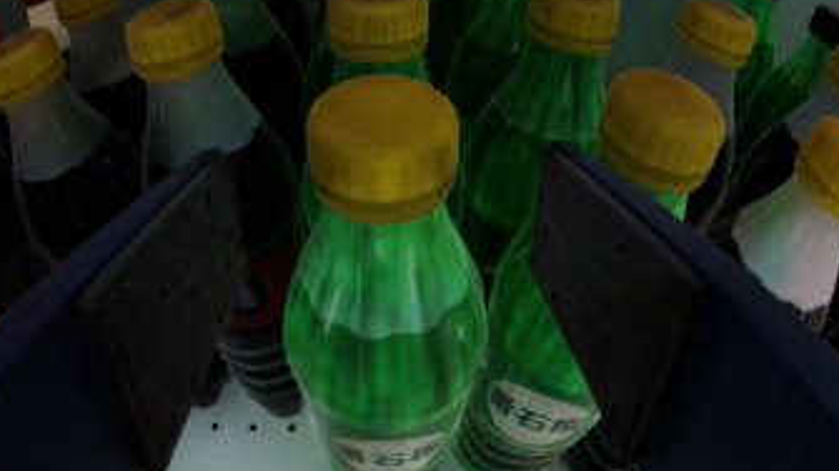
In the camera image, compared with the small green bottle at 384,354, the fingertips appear higher.
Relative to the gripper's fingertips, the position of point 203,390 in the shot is lower.
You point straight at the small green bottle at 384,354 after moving 0 mm to the left and 37 mm down.
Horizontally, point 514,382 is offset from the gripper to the right.
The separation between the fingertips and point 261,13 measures 157 mm.
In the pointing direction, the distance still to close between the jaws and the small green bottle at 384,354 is 7 mm.
